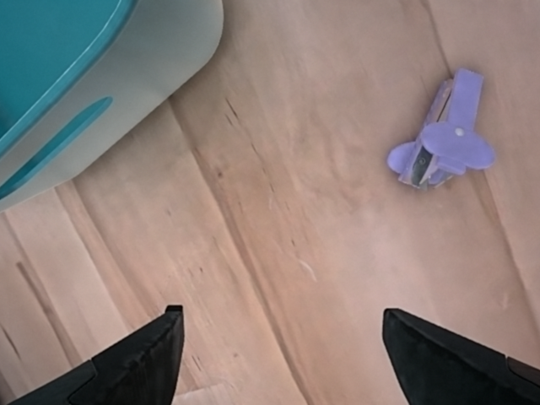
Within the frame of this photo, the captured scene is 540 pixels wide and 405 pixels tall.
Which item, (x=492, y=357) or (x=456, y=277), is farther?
(x=456, y=277)

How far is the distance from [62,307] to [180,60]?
0.634 ft

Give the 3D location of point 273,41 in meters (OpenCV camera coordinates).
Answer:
(0.002, -0.084, 0.185)

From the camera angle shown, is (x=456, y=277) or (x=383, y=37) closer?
(x=383, y=37)

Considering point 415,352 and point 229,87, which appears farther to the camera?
point 229,87

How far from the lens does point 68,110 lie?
0.092 meters

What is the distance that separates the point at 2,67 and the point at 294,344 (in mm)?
242

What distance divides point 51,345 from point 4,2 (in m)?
0.220

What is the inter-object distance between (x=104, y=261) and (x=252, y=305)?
0.100 m

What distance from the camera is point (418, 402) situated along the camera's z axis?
0.286 feet

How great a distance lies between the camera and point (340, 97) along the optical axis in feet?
0.614

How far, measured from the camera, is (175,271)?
219mm

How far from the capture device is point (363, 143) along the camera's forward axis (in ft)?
0.626

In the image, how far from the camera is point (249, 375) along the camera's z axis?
0.229m

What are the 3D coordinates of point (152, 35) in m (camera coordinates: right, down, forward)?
(-0.032, -0.045, 0.093)

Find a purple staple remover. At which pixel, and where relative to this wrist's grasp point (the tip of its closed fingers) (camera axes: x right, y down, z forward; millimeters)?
(453, 108), offset (76, -78, 50)

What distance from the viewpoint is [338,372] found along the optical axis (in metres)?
0.221

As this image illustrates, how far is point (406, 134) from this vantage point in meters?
0.188
